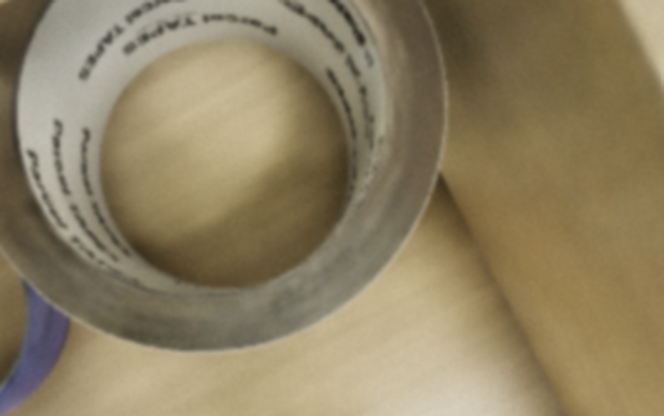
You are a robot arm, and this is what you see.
Calculate the distance from the clear tape roll @ (63, 43) to the surface at (257, 369).
(a) 0.058 m
(b) 0.100 m
(b) 0.100 m
The surface at (294, 379) or the clear tape roll @ (63, 43), which one's closer?
(a) the clear tape roll @ (63, 43)
(b) the surface at (294, 379)
(a) the clear tape roll @ (63, 43)
Order the surface at (185, 227) and the surface at (617, 103) by distance to the camera: which is closest?
(a) the surface at (617, 103)
(b) the surface at (185, 227)
(a) the surface at (617, 103)
what depth is the surface at (617, 392) at
(a) 0.258 m
(b) 0.120 m
(b) 0.120 m
